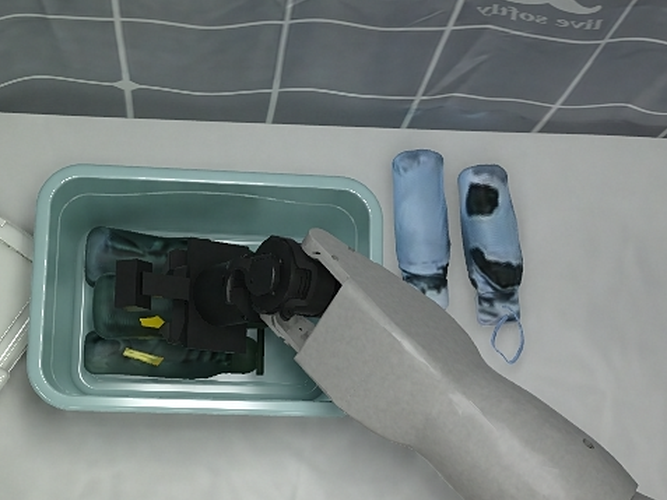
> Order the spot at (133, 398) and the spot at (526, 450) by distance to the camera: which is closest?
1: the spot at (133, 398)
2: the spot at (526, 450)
2
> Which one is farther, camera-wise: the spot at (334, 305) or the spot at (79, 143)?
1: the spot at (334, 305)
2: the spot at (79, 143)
2
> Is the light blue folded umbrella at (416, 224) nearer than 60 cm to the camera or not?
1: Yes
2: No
2
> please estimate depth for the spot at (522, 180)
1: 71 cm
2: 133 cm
2
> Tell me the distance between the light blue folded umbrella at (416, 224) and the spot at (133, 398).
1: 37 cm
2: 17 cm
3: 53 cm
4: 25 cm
1
